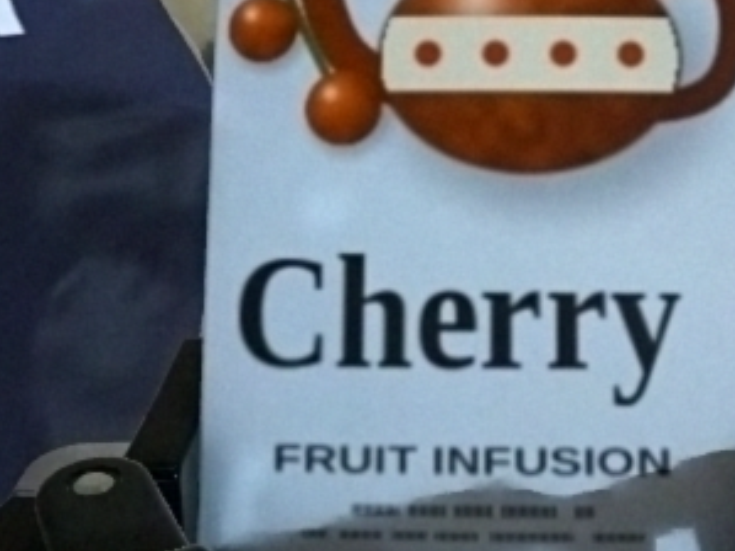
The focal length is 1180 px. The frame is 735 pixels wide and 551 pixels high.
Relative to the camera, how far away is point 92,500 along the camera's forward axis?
0.124m

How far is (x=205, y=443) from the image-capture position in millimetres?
144

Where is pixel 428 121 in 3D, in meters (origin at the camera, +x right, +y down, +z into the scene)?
(0.007, -0.018, 0.140)

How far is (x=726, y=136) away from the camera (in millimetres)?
138

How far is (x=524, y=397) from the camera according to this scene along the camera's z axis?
13.8 centimetres

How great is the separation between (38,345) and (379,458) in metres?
0.239

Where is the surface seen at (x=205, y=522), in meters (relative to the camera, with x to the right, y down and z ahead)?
(-0.019, 0.029, 0.143)

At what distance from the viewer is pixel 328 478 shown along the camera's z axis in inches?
5.53

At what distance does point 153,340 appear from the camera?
1.211 ft

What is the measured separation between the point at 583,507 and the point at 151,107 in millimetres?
262

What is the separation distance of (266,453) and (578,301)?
41 mm

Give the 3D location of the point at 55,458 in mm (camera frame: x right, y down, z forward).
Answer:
(-36, 21, 143)

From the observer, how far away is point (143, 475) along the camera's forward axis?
12.8 centimetres

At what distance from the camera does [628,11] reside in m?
0.139

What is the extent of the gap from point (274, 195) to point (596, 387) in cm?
4.4

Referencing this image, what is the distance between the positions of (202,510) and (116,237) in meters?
0.234

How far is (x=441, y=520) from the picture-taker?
0.138 m
